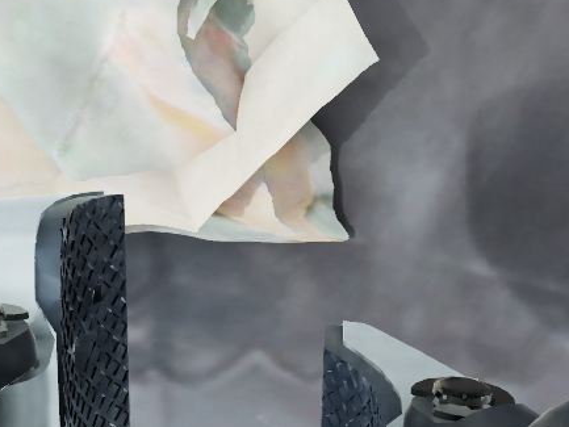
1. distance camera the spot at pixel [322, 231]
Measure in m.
0.167 m.
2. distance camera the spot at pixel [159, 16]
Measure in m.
0.134 m.
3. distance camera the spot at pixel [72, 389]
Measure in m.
0.091 m.
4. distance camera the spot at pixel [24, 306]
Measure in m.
0.078 m.
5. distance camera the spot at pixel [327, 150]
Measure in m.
0.158 m.
